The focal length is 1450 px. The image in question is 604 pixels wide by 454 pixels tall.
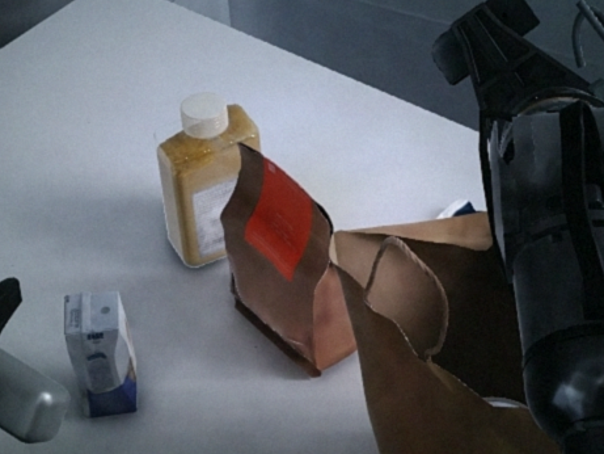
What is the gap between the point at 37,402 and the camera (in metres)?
0.559

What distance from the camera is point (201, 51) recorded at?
1.570 metres

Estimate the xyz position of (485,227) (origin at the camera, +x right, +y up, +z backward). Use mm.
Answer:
(126, 0, -1000)

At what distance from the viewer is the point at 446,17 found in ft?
6.072

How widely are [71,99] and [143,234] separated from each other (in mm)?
232

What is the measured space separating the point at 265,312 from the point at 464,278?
22.2 cm

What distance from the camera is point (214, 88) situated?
1.520 m

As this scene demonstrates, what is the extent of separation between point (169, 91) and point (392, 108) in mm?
235

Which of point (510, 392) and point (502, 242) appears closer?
point (502, 242)

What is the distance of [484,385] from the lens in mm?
1113

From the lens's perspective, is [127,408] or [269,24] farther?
[269,24]

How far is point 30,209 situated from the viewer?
139.2 centimetres

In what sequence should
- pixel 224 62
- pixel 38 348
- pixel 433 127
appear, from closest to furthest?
pixel 38 348 → pixel 433 127 → pixel 224 62

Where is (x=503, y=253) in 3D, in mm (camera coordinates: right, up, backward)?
(79, -10, -568)

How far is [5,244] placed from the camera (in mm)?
1356

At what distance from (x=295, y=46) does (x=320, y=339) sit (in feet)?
3.002

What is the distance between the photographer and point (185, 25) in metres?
1.608
